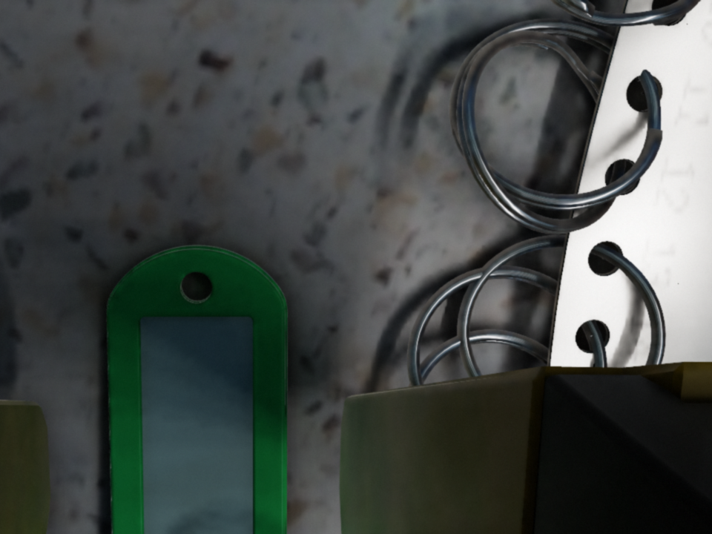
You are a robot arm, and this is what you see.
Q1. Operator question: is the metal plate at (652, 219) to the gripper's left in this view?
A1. no

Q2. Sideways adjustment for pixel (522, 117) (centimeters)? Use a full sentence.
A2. The horizontal offset in the image from the tool tip to pixel (522, 117) is 3.8 cm to the right.

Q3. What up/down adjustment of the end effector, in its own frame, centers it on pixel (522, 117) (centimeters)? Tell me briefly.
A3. The gripper should go 3.5 cm up.

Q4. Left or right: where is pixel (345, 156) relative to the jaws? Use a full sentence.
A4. With the gripper as reference, pixel (345, 156) sits to the right.

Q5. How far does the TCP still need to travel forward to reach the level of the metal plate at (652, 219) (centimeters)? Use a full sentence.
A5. The along-axis distance from the fingertips to the metal plate at (652, 219) works out to 0.8 cm.

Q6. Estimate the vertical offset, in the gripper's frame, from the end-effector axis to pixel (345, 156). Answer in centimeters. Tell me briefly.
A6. You'd move 3.0 cm up.

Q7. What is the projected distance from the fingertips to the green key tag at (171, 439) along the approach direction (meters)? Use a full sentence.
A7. Along where the gripper points, the separation between its tips and the green key tag at (171, 439) is 0.009 m.

